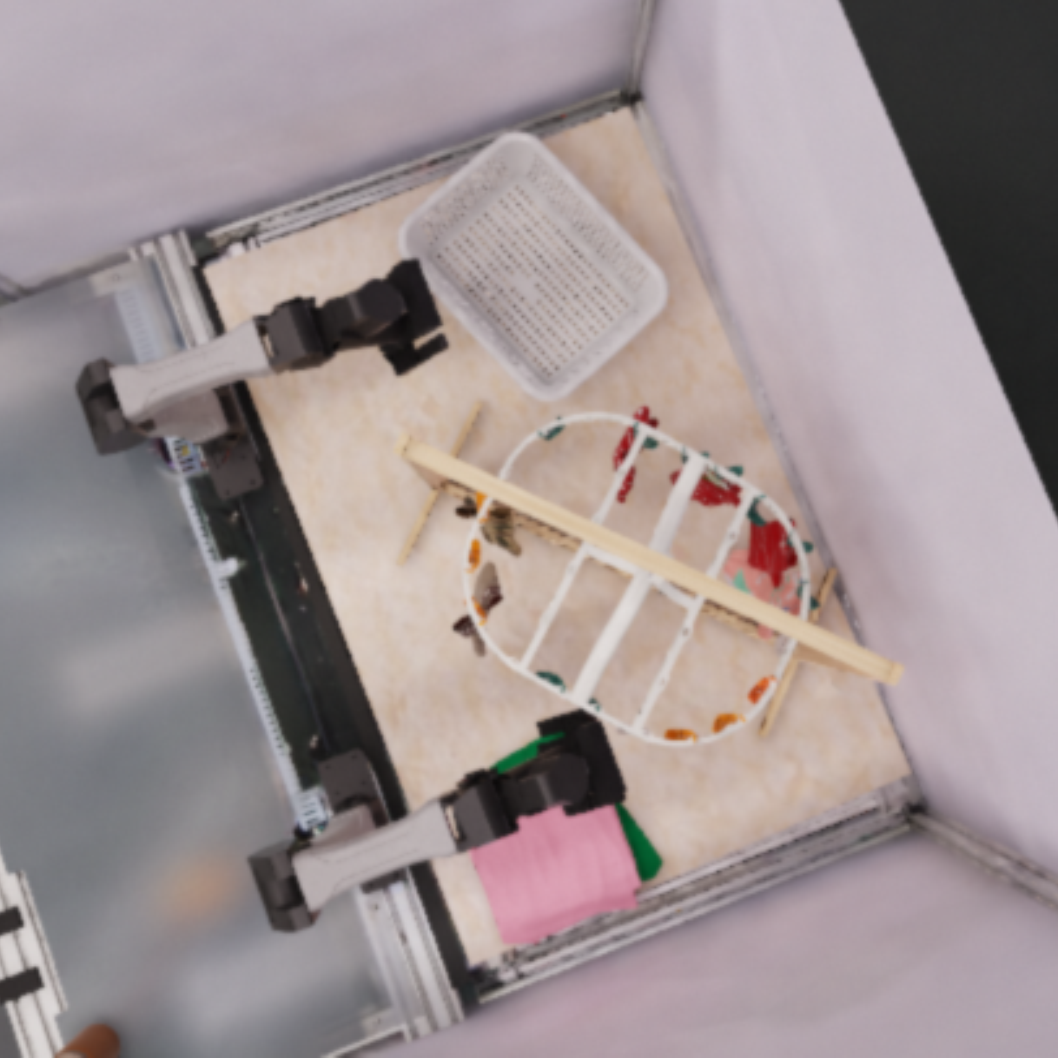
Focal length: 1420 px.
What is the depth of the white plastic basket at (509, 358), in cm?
209.2
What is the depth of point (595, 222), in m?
2.111
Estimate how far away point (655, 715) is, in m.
2.109
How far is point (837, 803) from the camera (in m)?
2.105
